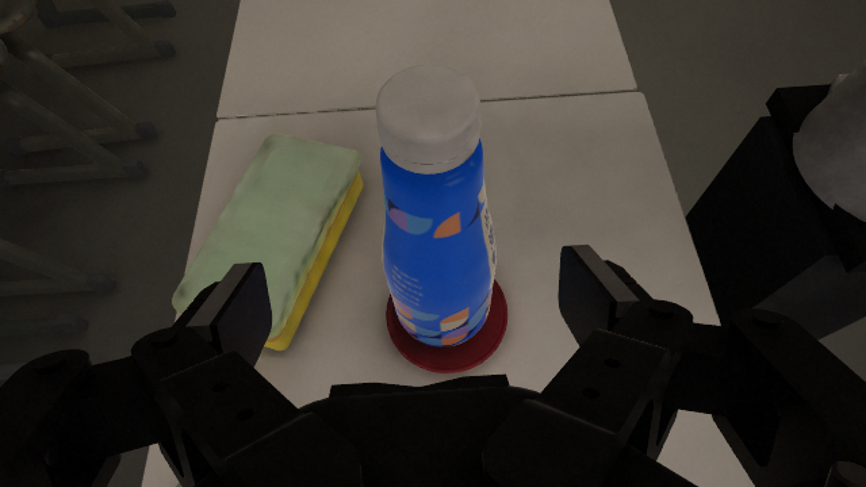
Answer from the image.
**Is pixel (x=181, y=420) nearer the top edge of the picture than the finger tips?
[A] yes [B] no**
B

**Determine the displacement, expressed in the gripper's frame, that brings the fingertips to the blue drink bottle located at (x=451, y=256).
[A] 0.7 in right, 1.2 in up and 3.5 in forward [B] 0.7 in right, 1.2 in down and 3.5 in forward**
B

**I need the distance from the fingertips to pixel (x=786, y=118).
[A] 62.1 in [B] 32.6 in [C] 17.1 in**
C

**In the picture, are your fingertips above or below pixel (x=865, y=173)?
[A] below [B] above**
A

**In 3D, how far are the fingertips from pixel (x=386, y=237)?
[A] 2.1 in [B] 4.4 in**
B

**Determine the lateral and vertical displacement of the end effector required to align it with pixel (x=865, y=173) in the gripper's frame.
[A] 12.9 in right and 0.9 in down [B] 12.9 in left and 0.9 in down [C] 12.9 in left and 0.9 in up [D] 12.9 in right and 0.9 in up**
A

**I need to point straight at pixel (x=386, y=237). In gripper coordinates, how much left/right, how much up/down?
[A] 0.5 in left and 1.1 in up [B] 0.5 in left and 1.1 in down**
B

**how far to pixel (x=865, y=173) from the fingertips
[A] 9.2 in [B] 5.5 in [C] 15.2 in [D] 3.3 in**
C

